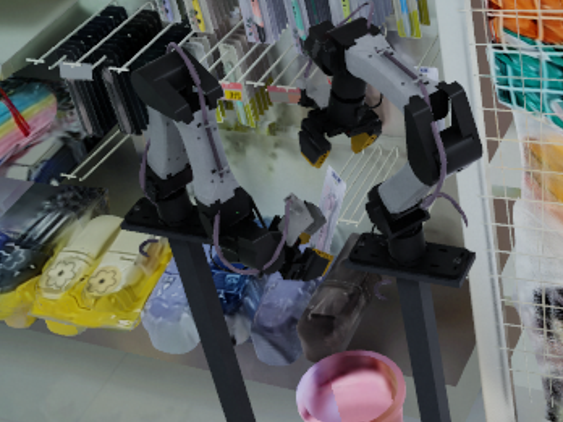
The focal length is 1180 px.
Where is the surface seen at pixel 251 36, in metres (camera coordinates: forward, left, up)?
(2.222, 0.056, 0.329)

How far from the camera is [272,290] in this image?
2.588m

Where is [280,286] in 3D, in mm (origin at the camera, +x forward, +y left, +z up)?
(2587, 1, -165)

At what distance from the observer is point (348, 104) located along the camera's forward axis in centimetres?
187.6

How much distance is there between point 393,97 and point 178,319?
1031 millimetres

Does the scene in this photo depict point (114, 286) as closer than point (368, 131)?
No

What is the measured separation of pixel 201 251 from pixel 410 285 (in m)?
0.447

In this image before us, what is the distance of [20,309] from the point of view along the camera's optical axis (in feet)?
9.102

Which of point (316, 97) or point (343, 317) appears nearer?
point (316, 97)

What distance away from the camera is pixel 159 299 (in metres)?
2.629

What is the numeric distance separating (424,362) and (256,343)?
51.7cm

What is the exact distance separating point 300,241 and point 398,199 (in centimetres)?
26.0

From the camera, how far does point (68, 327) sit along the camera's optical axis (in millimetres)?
2736

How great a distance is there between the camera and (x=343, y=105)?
1880 millimetres

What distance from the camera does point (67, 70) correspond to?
231.7 centimetres

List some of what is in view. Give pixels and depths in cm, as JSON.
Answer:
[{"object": "pink bucket", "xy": [337, 390], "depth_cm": 249.5}]

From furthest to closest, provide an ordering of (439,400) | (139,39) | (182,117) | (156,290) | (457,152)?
1. (156,290)
2. (139,39)
3. (439,400)
4. (182,117)
5. (457,152)

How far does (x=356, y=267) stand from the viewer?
6.599 feet
